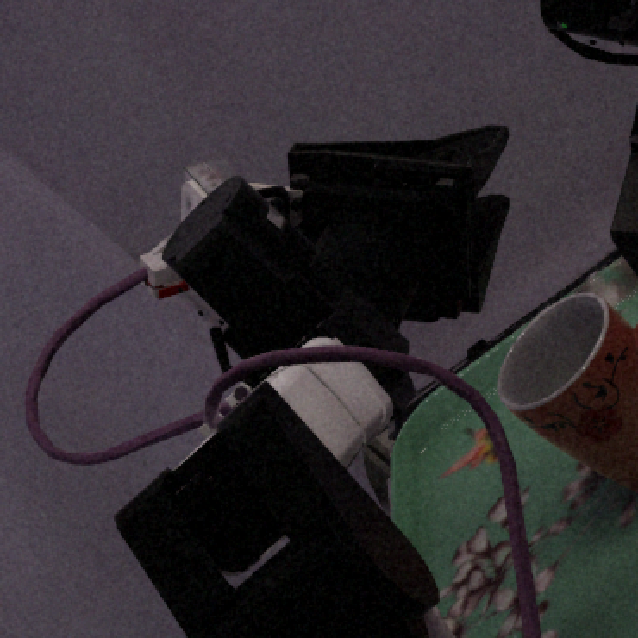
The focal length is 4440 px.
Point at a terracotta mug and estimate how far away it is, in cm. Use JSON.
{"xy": [609, 430], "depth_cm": 248.2}
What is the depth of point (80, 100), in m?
2.689
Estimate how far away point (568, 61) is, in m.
2.694
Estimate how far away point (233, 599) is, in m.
1.929
